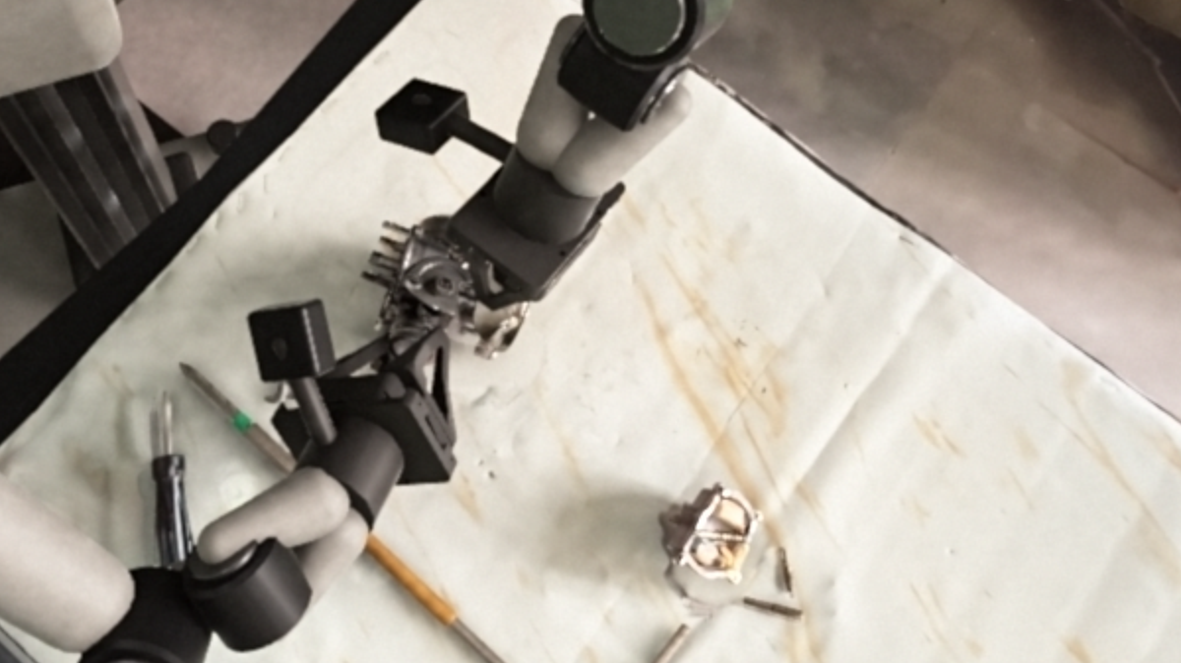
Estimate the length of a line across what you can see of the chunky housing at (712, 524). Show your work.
Physical span ≈ 5.5 cm
Edges: (695, 572), (726, 489)
Span in the image = sqrt((726 - 695)^2 + (572 - 489)^2) = 89 px
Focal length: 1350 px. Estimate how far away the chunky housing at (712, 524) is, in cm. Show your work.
Depth = focal length * physical span / span in the image = 1350 * 5.5 / 89 = 83.4 cm
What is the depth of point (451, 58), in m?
1.03
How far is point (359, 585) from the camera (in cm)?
86.7
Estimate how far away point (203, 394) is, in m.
0.90
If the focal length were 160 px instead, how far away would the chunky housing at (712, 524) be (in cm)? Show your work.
Depth = focal length * physical span / span in the image = 160 * 5.5 / 89 = 9.9 cm
